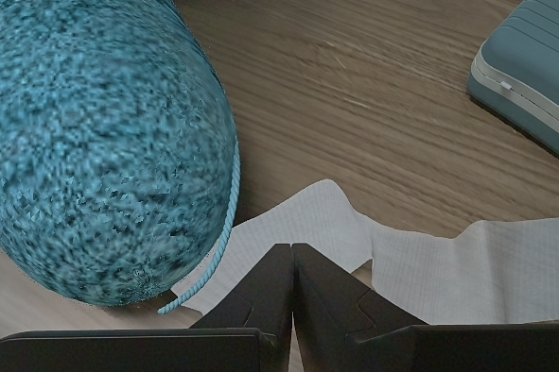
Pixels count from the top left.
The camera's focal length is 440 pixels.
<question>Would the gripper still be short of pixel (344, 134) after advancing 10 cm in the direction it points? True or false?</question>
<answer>true</answer>
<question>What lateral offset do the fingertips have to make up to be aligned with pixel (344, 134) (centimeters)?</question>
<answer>4.0 cm right</answer>
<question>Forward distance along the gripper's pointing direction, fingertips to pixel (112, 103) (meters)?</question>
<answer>0.046 m</answer>
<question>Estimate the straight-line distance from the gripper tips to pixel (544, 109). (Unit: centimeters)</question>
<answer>19.2 cm</answer>
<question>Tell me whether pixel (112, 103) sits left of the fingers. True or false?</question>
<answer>true</answer>
